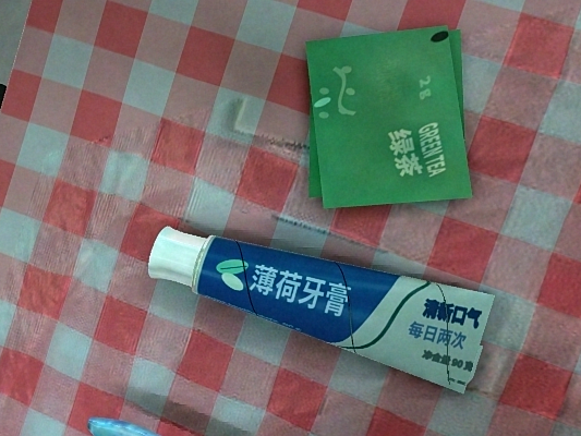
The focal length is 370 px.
Q1. How far off is pixel (98,106) from whoever took this picture? Report lengths in centimetres.
A1. 23.5 cm

Q2. closer one? pixel (267,261) / pixel (164,221)
A2. pixel (267,261)

Q3. Tell me the distance between the green packet near (312,183) and pixel (449,7). Report lengths in centimetres.
A3. 12.9 cm

Q4. please estimate depth for the green packet near (312,183)
Report lengths in centimetres.
A4. 21.8 cm

Q5. How far are pixel (267,261) and pixel (140,23) from each other? Report lengths in centimetres.
A5. 17.5 cm

Q6. Does pixel (449,7) fall at a range of less than 45 cm from the camera?
A6. yes

Q7. For this image, determine the depth of pixel (140,23). Report lengths in centimetres.
A7. 23.2 cm

Q8. Estimate how far from the lens pixel (51,91) is. Report lengths in centimetres.
A8. 23.8 cm

